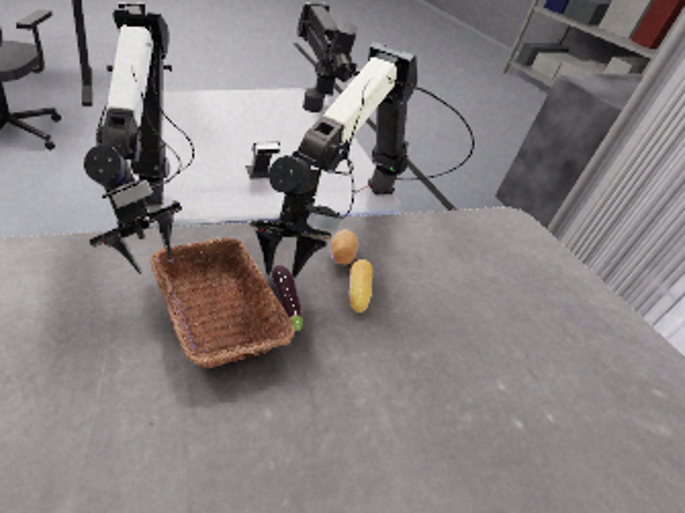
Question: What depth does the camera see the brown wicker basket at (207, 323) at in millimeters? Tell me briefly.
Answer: About 847 mm.

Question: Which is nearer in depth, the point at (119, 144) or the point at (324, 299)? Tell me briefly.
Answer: Should be the point at (119, 144).

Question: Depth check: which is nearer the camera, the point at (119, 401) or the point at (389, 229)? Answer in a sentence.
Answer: The nearer one is the point at (119, 401).

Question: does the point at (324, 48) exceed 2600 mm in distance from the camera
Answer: Nope

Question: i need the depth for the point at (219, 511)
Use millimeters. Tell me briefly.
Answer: 630 mm or so.

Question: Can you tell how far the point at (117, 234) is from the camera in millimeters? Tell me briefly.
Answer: Roughly 759 mm from the viewpoint.

